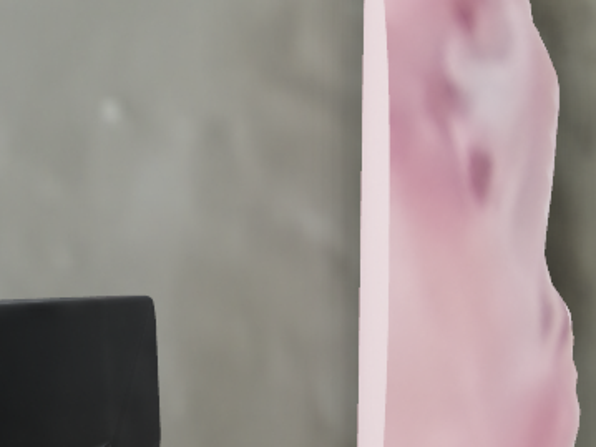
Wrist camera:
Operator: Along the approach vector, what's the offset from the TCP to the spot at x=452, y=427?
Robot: about 1.3 inches
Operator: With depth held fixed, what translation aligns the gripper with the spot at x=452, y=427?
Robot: right 0.1 inches, down 0.9 inches
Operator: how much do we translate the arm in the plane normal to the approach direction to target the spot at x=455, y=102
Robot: right 0.1 inches, up 0.4 inches
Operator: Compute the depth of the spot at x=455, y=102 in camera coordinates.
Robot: about 5.7 inches
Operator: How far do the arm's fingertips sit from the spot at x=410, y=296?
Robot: about 1.3 inches
